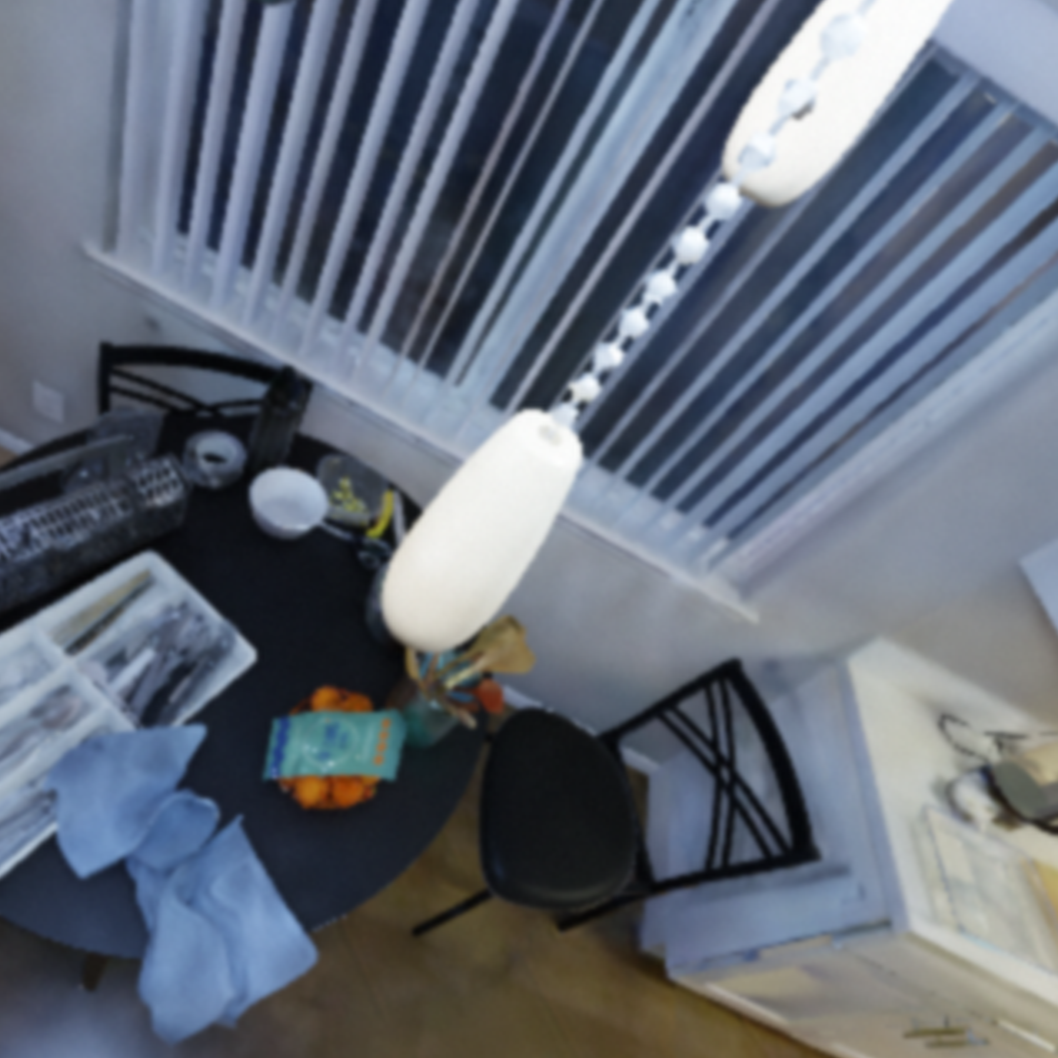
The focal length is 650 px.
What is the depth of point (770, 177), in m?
0.10
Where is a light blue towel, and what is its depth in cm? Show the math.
Location: (231, 923)
Edge pixels: (107, 735), (245, 1011)
Apparent size = sqrt((245 - 107)**2 + (1011 - 735)**2) = 309 px
True size ~ 42.1 cm
Distance = focal length * true size / apparent size = 650 * 42.1 / 309 = 88.6 cm
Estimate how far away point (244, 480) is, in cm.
144.3
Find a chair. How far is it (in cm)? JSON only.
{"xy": [590, 820], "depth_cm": 156.7}
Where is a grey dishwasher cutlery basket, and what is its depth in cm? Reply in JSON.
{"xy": [38, 557], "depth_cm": 101.6}
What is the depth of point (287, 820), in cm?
104.5
